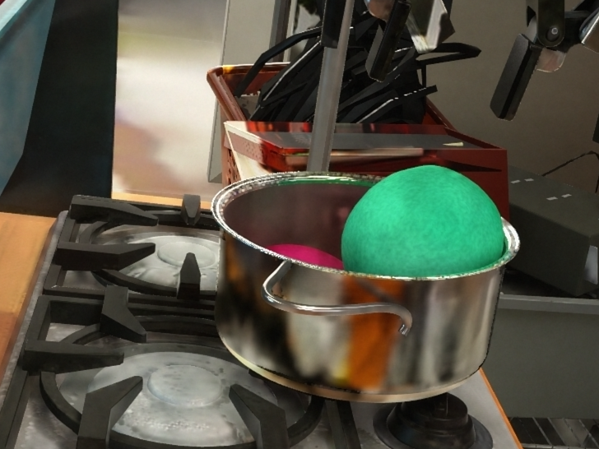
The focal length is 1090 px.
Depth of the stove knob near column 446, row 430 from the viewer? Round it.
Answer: Roughly 17 inches
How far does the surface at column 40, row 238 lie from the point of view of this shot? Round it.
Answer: Roughly 25 inches
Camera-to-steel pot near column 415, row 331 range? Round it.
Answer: Roughly 16 inches
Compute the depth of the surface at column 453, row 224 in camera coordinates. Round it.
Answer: Roughly 17 inches
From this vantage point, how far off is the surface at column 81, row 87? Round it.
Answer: Roughly 25 inches
